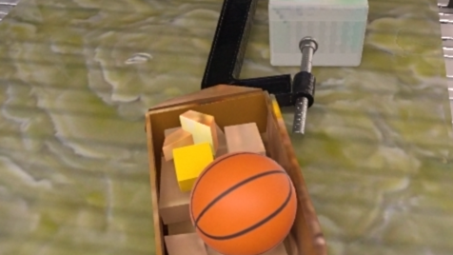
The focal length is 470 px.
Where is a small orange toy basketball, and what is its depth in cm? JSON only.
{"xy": [245, 197], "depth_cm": 24.3}
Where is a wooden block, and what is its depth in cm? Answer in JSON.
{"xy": [184, 253], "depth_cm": 28.0}
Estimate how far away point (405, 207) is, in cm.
44.2
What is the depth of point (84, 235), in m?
0.424
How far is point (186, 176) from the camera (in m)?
0.292
